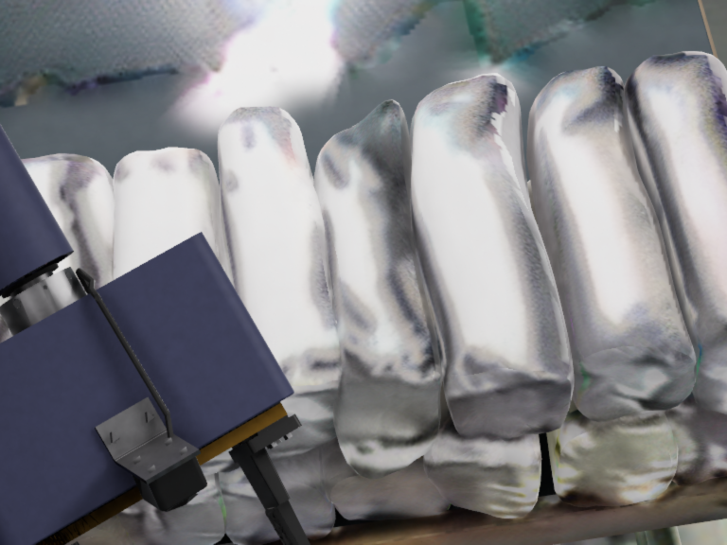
Camera-to-wrapped packet seen at 487,294 range?
A: 1.77 metres
B: 3.87 metres
Answer:
A: 1.77 metres
Give me the direct distance from the wrapped packet seen at 487,294 to the surface at 231,200.
A: 0.09 metres
B: 0.05 metres
C: 0.16 metres
Answer:
C: 0.16 metres
I'd like to know how much farther the surface at 338,50 is than the surface at 474,202 from where the camera is.
A: 0.61 metres
B: 0.29 metres
Answer:
B: 0.29 metres
Is the surface at 716,524 located more distant from the camera compared to the surface at 231,200?
A: No
B: Yes
Answer:
B: Yes
Camera-to-surface at 449,270 range?
A: 1.01 metres
B: 0.57 metres
C: 3.16 metres
D: 1.78 metres
Answer:
D: 1.78 metres
How far away does the surface at 719,506 sit from the point where this was shot?
A: 1.88 metres
B: 0.95 metres
C: 7.29 metres
D: 3.70 metres
Answer:
A: 1.88 metres
depth from camera for the surface at 167,518
A: 0.61 metres
B: 1.81 metres
C: 3.13 metres
D: 1.05 metres
Answer:
B: 1.81 metres
